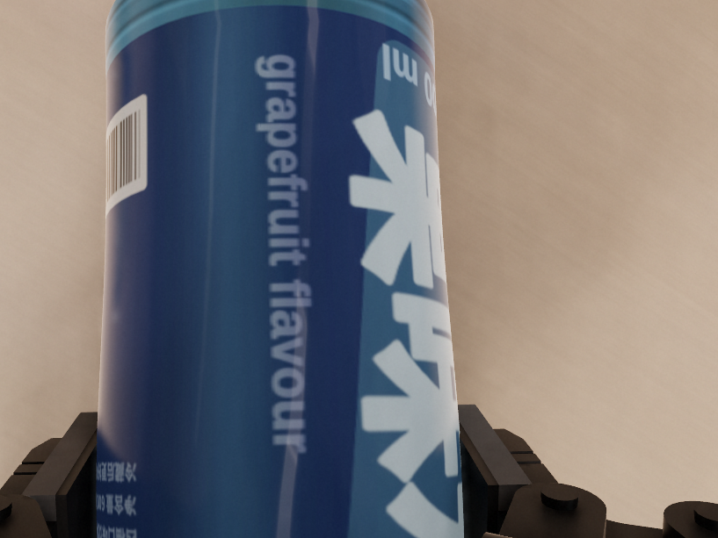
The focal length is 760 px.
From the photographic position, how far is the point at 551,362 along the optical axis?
242 millimetres

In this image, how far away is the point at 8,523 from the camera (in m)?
0.099

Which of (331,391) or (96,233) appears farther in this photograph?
(96,233)

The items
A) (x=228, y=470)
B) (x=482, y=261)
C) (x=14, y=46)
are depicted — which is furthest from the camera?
(x=482, y=261)

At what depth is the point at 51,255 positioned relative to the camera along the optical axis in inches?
7.95

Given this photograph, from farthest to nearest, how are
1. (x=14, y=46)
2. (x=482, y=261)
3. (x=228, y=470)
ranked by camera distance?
1. (x=482, y=261)
2. (x=14, y=46)
3. (x=228, y=470)

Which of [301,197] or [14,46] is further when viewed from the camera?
[14,46]

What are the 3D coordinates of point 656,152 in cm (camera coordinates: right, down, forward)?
(9.4, -3.8, 25.1)

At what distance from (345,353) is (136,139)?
5.1 centimetres

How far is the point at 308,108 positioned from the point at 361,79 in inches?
0.46

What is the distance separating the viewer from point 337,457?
0.360ft

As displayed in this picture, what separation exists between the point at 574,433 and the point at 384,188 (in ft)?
0.490

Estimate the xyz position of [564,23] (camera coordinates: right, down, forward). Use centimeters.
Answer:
(6.4, -7.7, 24.1)

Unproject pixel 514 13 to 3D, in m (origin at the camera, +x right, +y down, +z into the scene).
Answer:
(0.048, -0.079, 0.237)

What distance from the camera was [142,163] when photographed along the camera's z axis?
124mm

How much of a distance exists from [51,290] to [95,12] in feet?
0.255

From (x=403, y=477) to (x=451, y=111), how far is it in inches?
5.61

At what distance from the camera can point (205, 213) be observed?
117mm

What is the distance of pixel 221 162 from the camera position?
4.64 inches

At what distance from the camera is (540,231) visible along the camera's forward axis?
240 millimetres

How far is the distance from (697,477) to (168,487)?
0.662ft

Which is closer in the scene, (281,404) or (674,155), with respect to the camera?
(281,404)

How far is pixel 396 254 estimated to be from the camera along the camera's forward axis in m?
0.123
